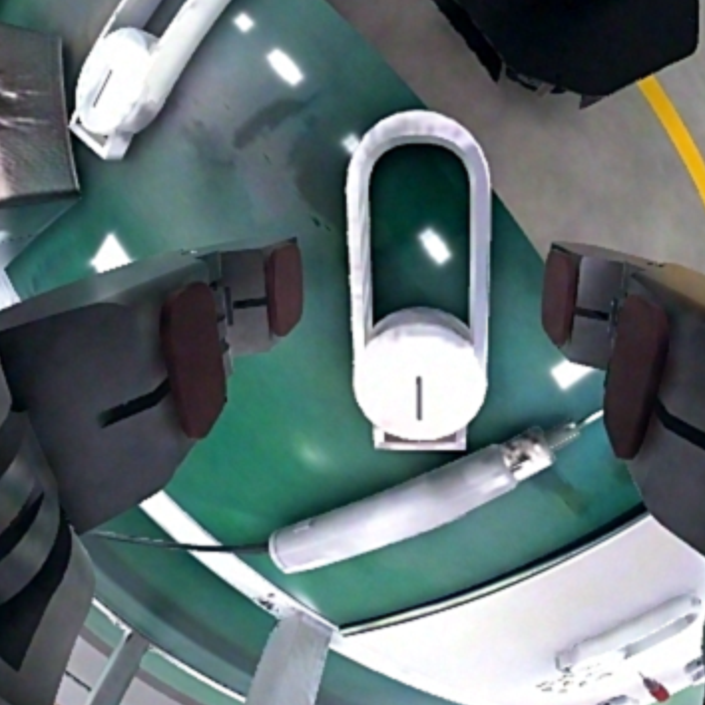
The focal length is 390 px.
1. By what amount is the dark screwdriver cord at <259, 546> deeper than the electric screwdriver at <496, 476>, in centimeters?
Approx. 8 centimetres
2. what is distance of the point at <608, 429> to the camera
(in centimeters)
Approx. 7 centimetres
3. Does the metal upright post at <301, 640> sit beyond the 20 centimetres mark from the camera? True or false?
True
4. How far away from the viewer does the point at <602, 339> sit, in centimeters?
Approx. 10 centimetres
